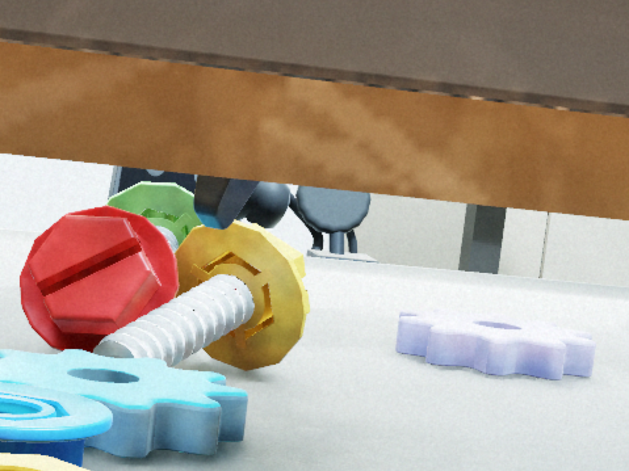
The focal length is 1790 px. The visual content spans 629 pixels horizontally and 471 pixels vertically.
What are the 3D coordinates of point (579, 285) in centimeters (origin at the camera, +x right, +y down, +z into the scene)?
(10.1, 1.9, 68.3)

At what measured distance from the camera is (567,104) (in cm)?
10.8

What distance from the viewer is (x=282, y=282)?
39.9 centimetres

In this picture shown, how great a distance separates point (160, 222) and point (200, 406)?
0.18 metres

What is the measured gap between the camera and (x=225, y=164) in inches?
8.28

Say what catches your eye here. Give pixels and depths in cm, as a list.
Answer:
- purple gear [452,335]: 45.4 cm

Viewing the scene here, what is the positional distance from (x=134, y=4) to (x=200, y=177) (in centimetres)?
18.0

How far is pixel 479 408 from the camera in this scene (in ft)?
1.32

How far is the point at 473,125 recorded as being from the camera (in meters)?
0.22

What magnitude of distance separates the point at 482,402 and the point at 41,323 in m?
0.10

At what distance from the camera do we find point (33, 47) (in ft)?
0.67

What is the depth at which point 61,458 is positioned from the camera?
276mm

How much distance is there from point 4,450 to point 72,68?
0.08 meters

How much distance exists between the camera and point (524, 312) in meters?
0.59

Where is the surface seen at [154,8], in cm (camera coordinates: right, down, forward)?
(-0.9, -1.3, 10.2)
